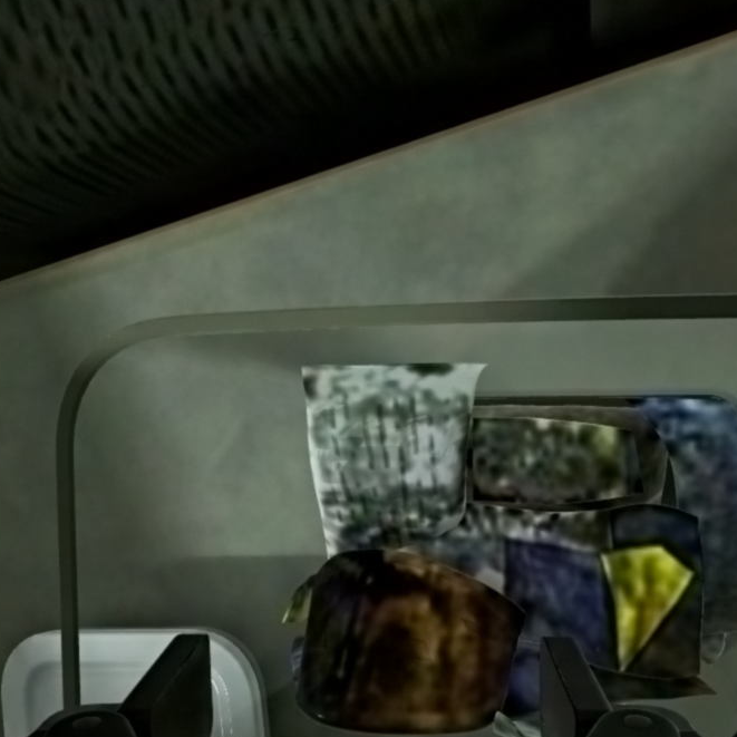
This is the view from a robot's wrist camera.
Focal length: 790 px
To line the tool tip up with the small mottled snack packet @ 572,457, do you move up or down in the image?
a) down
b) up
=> b
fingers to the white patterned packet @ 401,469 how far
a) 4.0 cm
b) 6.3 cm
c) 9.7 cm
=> b
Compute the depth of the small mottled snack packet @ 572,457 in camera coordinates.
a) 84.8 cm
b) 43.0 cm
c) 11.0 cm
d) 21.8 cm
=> d
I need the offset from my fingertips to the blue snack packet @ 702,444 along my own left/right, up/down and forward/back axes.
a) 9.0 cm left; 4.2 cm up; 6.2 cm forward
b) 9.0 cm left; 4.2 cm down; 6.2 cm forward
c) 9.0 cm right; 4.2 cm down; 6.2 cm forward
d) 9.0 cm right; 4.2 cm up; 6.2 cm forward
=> d
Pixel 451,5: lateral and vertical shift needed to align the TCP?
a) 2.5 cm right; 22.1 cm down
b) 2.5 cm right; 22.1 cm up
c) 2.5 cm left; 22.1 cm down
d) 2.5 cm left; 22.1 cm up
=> b
